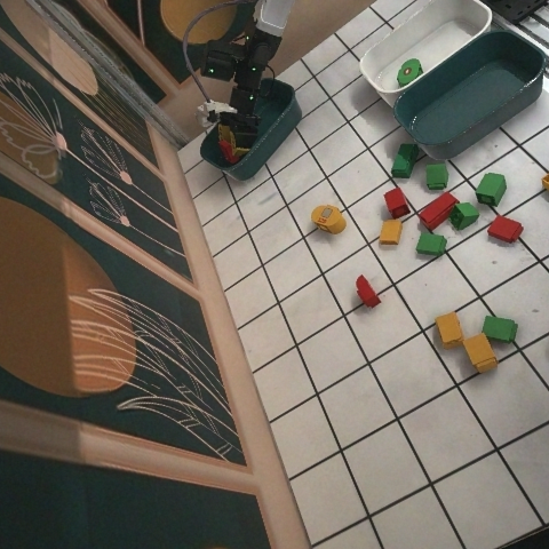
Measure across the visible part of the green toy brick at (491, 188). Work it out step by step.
Actual size ≈ 5.4 cm
Endpoints: (483, 204), (499, 174)
Apparent size = √((499 - 483)² + (204 - 174)²) = 34 px
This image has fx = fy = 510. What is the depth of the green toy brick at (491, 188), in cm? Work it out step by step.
Depth = focal length · actual size / apparent size = 510 · 5.4 / 34 = 81.0 cm
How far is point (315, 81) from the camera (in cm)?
119.2
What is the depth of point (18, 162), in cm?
65.5
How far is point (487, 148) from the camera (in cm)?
88.4
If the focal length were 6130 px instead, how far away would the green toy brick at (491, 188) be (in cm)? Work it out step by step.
Depth = focal length · actual size / apparent size = 6130 · 5.4 / 34 = 973.6 cm
